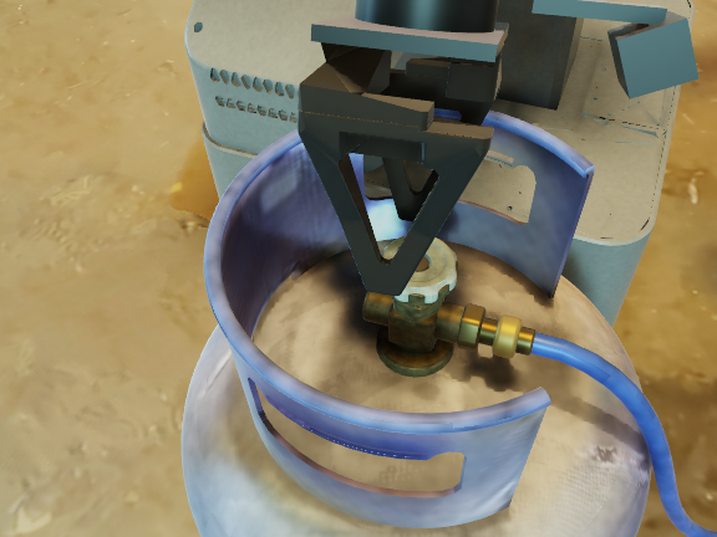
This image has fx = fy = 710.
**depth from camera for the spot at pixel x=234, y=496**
It's roughly 39.0 centimeters from the lens.

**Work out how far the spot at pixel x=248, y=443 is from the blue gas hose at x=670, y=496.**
Around 27.1 centimeters, point to point.

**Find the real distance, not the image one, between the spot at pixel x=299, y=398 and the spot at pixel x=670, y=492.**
About 29.0 centimeters.

